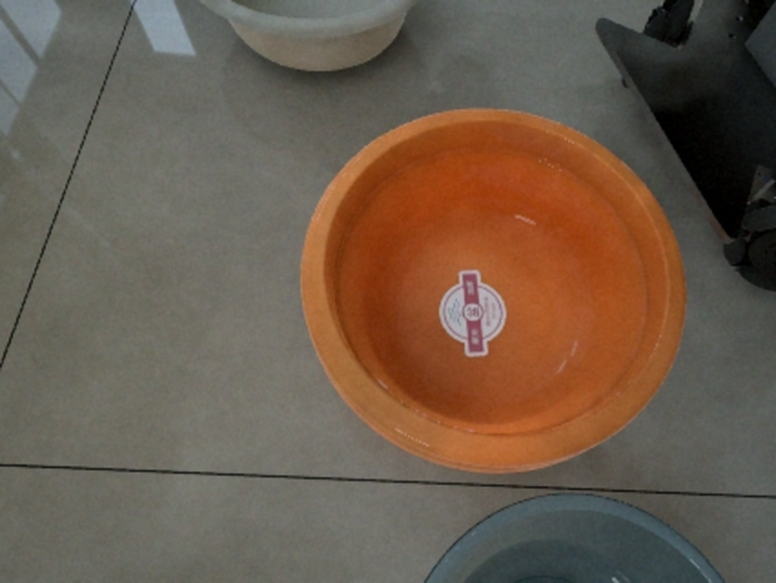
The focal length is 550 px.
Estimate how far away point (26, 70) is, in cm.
63.8
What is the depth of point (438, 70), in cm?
70.4
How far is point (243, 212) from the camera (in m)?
0.594
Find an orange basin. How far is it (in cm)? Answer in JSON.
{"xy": [492, 257], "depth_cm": 56.0}
